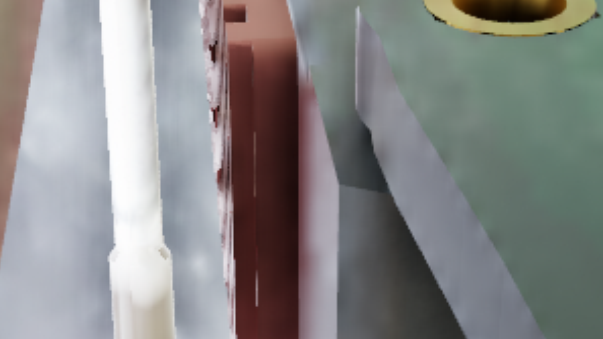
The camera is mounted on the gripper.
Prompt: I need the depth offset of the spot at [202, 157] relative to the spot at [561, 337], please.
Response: 11.0 cm.

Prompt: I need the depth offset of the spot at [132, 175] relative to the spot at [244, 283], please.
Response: 6.3 cm.

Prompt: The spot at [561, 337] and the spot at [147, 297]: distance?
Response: 10.3 cm.

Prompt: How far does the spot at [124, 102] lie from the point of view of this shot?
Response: 12.7 cm.

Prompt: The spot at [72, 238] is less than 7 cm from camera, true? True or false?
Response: False.

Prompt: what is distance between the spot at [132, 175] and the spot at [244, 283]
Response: 6.4 cm.

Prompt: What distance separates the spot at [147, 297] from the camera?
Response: 13.3 cm.

